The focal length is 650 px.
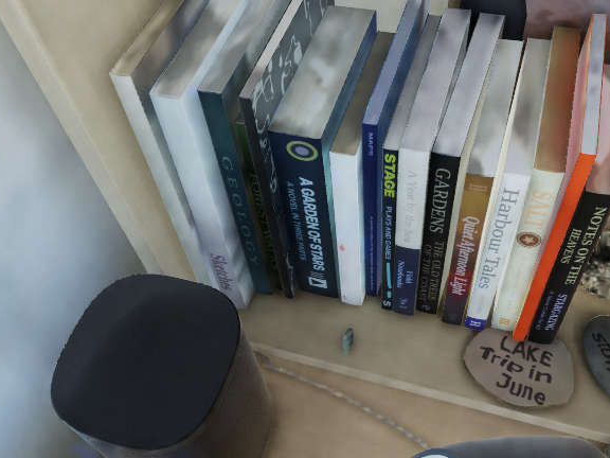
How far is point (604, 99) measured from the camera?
17.79 inches

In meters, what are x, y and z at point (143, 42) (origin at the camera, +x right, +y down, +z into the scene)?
(-0.102, -0.118, 0.413)

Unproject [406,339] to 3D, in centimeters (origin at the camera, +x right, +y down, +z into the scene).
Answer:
(8.9, 9.8, 57.4)

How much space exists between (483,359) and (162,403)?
0.28 metres

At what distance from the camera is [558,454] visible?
134 mm

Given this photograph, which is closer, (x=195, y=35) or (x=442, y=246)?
(x=195, y=35)

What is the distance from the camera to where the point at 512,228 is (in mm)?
450

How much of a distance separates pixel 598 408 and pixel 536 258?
0.15m

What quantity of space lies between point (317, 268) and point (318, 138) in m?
0.16

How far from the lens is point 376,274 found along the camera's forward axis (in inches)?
22.49

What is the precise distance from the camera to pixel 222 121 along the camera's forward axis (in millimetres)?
436

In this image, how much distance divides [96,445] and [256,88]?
25.5 cm

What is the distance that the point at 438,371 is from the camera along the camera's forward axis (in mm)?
554

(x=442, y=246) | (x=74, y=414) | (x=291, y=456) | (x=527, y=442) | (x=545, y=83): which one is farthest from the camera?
(x=291, y=456)

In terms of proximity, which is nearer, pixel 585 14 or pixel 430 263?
pixel 585 14

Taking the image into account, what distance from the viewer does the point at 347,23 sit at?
1.664 feet

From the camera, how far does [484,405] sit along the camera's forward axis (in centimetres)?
53.7
